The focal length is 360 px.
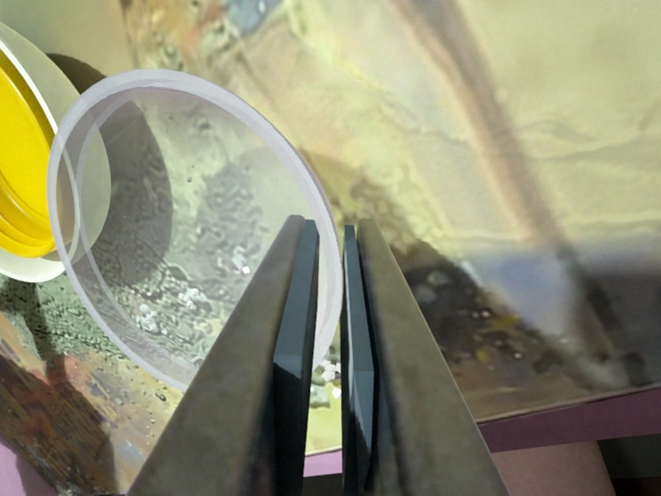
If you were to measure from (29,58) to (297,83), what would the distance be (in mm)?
67

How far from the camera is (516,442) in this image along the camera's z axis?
0.365 feet

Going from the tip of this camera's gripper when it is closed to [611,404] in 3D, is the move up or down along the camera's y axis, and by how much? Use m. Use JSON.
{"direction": "down", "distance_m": 0.038}

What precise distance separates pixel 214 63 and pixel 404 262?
2.99 inches

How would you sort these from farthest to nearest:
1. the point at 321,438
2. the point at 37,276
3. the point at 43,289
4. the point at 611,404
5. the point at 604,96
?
the point at 43,289 → the point at 321,438 → the point at 37,276 → the point at 611,404 → the point at 604,96

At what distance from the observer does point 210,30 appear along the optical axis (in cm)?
9.5

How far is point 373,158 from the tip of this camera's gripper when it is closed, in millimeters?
33

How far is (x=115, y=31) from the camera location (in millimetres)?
105

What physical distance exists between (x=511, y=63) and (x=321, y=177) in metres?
0.051

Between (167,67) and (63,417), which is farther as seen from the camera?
(63,417)

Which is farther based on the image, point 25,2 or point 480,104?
point 25,2

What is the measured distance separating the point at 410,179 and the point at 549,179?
3.1cm

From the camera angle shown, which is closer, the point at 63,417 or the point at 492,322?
the point at 492,322

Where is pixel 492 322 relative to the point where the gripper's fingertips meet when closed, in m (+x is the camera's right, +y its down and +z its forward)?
(0.045, 0.016, 0.020)

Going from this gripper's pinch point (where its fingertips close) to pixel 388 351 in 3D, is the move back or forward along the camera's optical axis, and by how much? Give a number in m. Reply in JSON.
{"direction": "back", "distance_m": 0.042}

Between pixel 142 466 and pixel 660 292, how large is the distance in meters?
0.105

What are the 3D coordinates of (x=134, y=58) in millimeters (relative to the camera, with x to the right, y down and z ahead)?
(-58, -56, 106)

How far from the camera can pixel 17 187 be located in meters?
0.131

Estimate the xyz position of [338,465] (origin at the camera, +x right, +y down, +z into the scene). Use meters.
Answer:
(0.003, 0.087, 0.145)

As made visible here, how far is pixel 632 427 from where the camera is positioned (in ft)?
0.317

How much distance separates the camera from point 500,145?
8.2 centimetres

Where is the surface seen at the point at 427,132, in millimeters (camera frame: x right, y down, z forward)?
(23, -28, 86)

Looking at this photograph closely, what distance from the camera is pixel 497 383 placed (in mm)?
105

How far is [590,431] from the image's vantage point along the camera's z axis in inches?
3.98

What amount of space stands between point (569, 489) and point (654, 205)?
16.46 inches

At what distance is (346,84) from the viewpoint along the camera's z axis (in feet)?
0.290

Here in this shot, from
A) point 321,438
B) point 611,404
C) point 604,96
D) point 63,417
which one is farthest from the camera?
point 63,417
